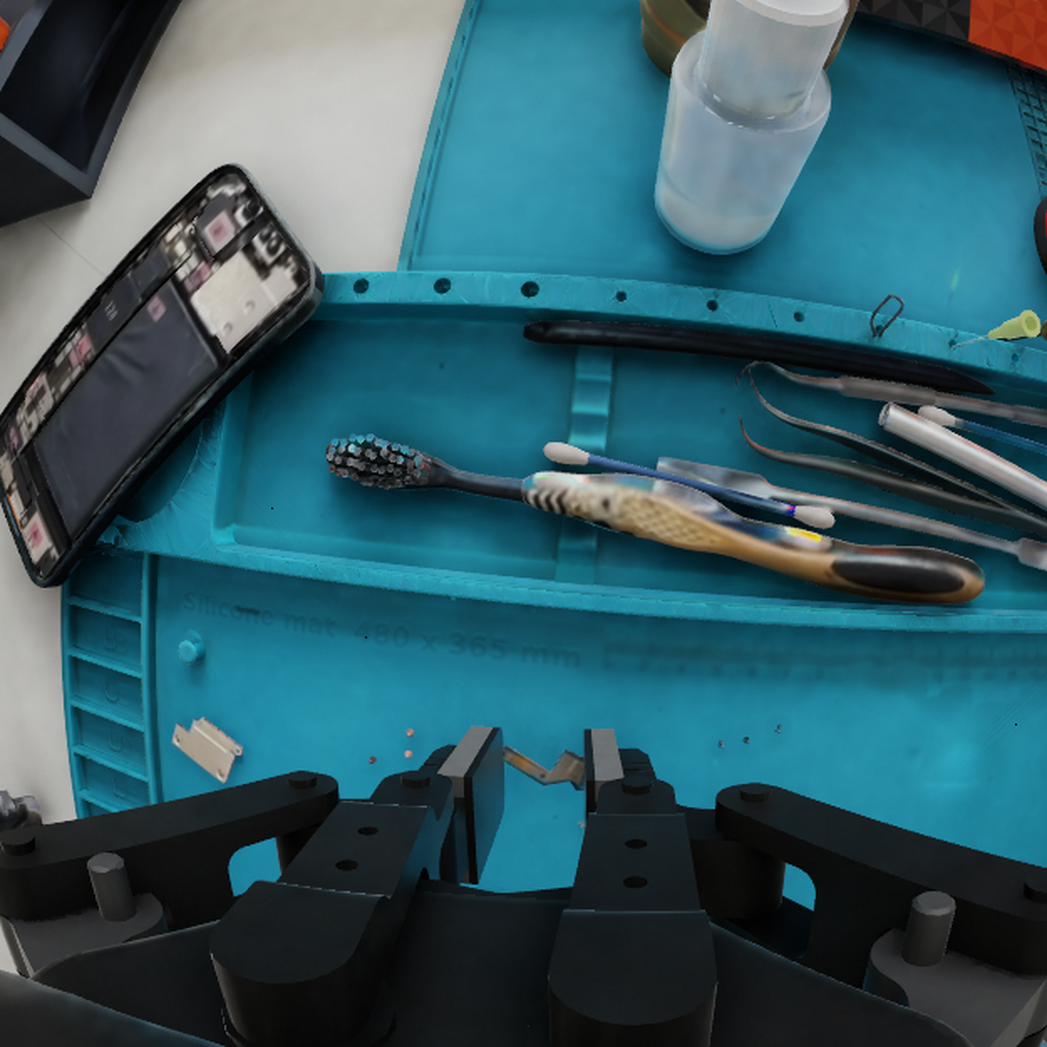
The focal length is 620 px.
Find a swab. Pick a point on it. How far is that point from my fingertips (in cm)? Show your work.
Where the fingertips would meet: pixel (541, 778), depth ≈ 12.7 cm
Swab: pixel (588, 459), depth ≈ 16.1 cm
Forward = object depth - fingertip depth = 16.1 - 12.7 = 3.4 cm
Right of the fingertips ≈ 1.1 cm
Down from the fingertips ≈ -7.2 cm
Distance = sqrt(forward^2 + right^2 + down^2) = sqrt(3.4^2 + 1.1^2 + (-7.2)^2) = 8.0 cm
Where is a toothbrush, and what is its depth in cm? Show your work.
Position in the image: (794, 555)
Edges: (650, 539), (663, 480)
Apparent span = sqrt((663 - 650)^2 + (539 - 480)^2) = 60 px
Actual span ≈ 1.5 cm
Depth = focal length * actual span / apparent span = 620 * 1.5 / 60 = 15.5 cm
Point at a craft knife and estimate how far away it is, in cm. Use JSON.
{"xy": [937, 441], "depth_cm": 15.6}
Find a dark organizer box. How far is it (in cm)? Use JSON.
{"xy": [74, 41], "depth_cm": 16.0}
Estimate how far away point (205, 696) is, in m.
0.166
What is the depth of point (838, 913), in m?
0.062
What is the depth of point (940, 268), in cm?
16.7
